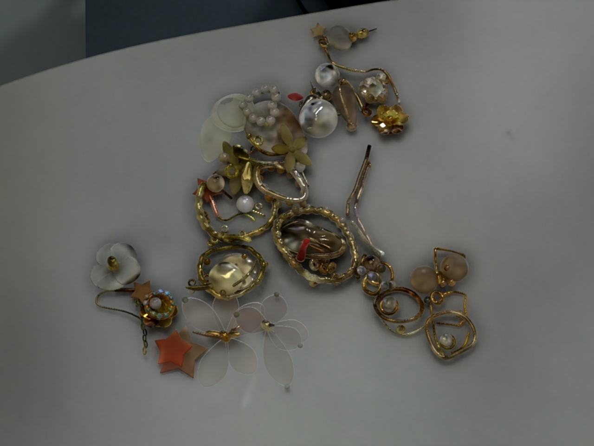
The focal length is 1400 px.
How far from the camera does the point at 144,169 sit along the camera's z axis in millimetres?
574

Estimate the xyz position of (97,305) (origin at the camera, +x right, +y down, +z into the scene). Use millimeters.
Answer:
(-79, 33, 552)

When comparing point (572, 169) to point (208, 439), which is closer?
point (208, 439)

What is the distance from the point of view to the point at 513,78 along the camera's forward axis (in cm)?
58.9

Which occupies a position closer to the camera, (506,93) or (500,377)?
(500,377)

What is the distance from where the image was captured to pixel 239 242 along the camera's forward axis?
0.562 meters

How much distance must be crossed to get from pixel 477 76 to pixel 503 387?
134mm

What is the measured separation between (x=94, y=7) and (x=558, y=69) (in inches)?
25.16

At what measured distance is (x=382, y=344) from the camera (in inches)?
21.55

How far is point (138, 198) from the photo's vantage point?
569 millimetres

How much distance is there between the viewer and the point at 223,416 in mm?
537

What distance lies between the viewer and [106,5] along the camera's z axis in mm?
1155

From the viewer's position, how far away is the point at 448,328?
55.0cm

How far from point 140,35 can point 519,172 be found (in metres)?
0.627

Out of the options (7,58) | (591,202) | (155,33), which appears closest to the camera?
(591,202)

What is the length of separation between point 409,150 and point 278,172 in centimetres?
5.5

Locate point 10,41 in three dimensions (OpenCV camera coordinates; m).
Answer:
(-0.293, -0.185, 1.428)
